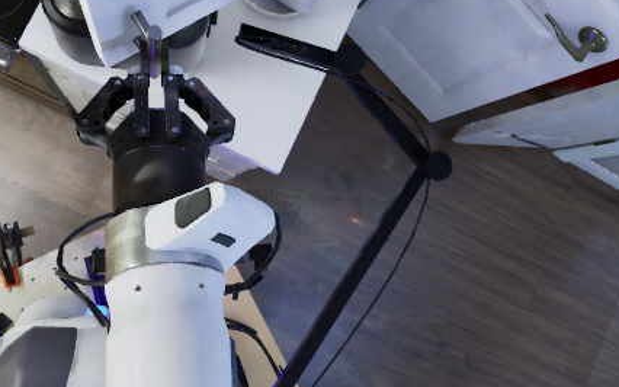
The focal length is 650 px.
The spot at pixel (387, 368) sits 2.19 metres from the camera.
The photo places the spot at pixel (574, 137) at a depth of 2.08 metres.
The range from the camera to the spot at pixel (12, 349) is 0.50 metres.
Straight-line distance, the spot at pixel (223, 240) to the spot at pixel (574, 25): 1.12 metres.
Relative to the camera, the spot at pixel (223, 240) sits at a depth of 0.48 metres.
